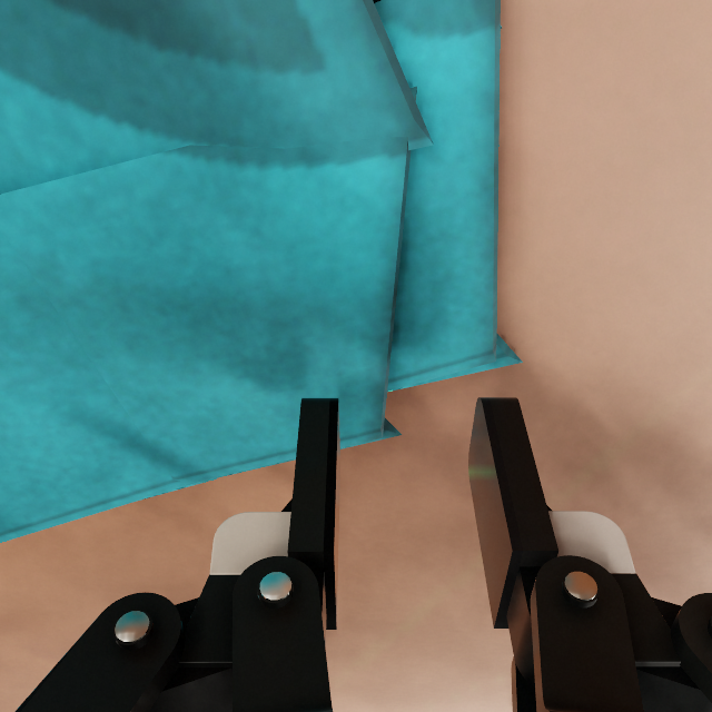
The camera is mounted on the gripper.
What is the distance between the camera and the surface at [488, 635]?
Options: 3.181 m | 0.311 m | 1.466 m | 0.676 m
0.311 m
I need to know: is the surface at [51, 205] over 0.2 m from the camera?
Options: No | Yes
No
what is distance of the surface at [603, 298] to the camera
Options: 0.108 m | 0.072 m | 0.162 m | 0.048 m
0.162 m
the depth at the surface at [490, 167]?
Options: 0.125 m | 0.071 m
0.125 m
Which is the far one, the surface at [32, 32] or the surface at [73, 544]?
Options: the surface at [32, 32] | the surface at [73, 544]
the surface at [73, 544]
